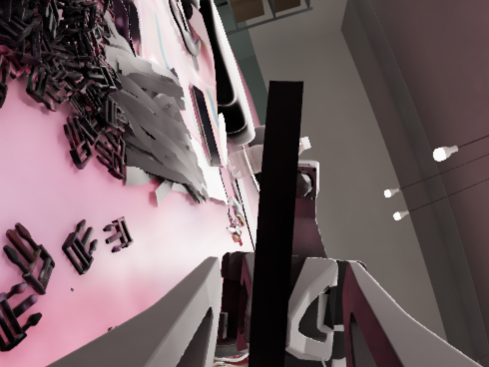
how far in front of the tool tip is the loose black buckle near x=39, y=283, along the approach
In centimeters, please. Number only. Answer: 2.1
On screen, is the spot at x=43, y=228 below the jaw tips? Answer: no
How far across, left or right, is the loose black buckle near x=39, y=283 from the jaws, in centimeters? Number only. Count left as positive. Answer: 12.2
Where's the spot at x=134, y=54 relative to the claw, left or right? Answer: left
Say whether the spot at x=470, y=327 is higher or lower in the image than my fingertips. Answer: lower
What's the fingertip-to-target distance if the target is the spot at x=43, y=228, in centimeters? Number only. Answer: 15.2
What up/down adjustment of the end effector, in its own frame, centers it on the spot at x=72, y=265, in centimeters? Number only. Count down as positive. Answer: 6.4
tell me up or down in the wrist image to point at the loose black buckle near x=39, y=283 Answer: down
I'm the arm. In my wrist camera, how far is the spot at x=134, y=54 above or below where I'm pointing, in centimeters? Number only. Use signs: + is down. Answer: -1.1
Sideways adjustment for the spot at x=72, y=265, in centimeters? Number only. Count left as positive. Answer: 13.0
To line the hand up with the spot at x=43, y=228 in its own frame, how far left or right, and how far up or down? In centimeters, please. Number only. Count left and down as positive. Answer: [13.7, 3.4]
